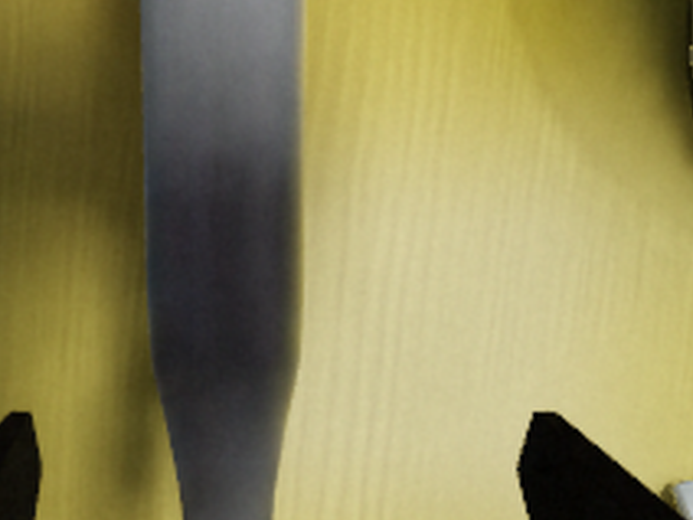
range the small grey brush near x=227, y=331 to the spot at x=168, y=240 - 23 mm
the spot at x=253, y=89 observed depth - 138 mm
the small grey brush near x=227, y=331 distance to camera - 149 mm
the spot at x=178, y=4 z-depth - 130 mm
depth at the spot at x=269, y=14 - 135 mm
point-to-point distance the spot at x=178, y=4–the spot at x=269, y=488 - 102 mm
